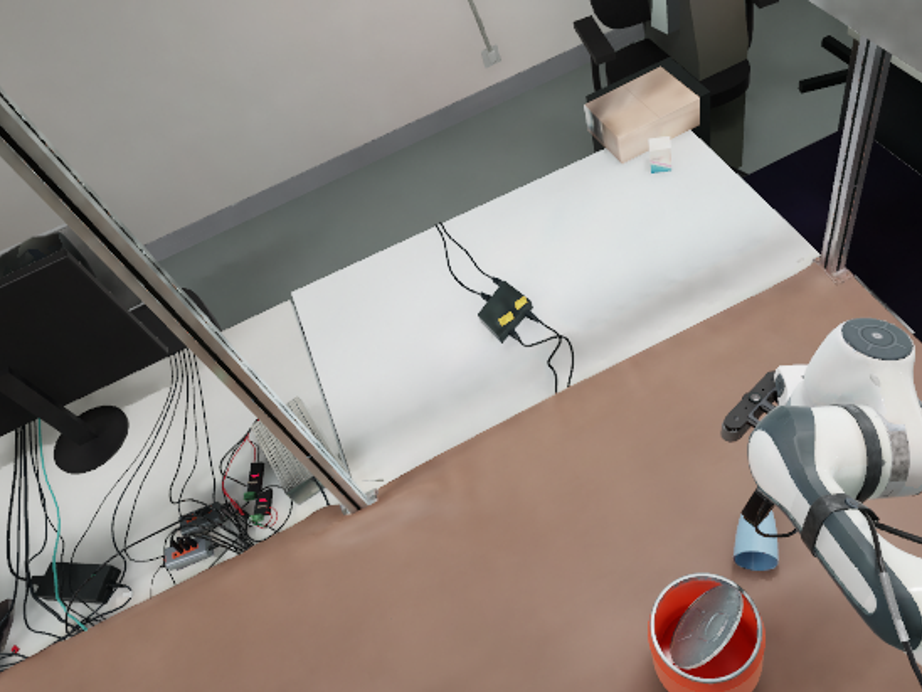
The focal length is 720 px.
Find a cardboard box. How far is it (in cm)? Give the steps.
Pixel: (640, 118)
Edges: (596, 137), (690, 91)
Apparent size = sqrt((690 - 596)**2 + (137 - 91)**2) = 105 px
Physical size ~ 28.7 cm
Distance = focal length * physical size / apparent size = 720 * 28.7 / 105 = 196.8 cm
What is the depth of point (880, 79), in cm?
126.3
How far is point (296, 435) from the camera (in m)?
1.295
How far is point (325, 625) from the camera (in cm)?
144.3
